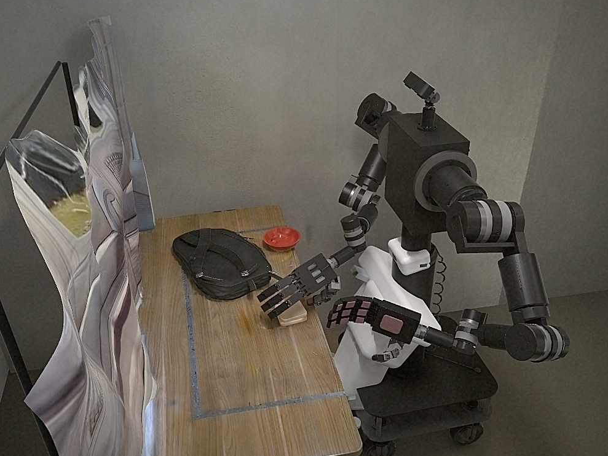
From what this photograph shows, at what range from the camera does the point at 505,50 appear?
2657 mm

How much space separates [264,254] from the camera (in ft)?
7.76

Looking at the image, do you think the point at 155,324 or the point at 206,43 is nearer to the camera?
the point at 155,324

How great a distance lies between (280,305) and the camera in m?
1.99

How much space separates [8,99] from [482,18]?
82.04 inches

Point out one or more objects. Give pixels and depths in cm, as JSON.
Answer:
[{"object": "red bowl", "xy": [273, 237], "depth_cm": 255.8}, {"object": "black backpack", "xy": [233, 272], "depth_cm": 224.9}]

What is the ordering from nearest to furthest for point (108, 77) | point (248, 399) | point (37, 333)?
point (248, 399)
point (108, 77)
point (37, 333)

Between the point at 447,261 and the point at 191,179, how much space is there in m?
1.52

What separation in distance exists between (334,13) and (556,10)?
3.428 feet

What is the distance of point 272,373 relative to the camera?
186.3 cm

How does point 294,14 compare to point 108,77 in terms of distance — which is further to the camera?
point 294,14

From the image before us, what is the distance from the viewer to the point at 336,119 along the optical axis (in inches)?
105.46

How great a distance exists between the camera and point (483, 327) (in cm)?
173.4

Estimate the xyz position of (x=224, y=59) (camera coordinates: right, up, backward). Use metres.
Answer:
(-0.341, 0.726, -2.442)

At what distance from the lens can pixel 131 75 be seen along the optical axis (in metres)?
2.41

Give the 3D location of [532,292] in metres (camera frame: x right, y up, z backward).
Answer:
(0.619, -0.176, -1.536)

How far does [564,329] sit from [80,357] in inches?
116.93

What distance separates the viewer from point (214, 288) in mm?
2172
